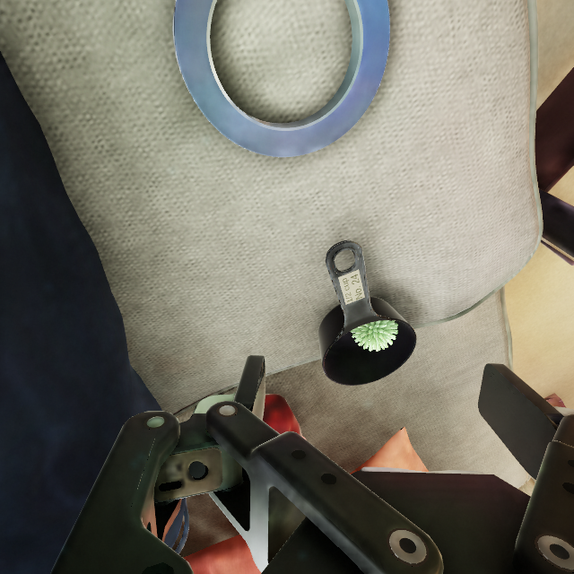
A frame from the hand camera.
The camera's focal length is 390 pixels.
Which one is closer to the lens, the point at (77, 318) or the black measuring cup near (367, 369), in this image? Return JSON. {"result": "point at (77, 318)"}
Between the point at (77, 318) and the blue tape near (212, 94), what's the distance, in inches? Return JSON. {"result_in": 5.3}
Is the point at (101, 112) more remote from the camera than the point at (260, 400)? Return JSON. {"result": true}
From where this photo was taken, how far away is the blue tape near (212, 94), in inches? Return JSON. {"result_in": 7.8}
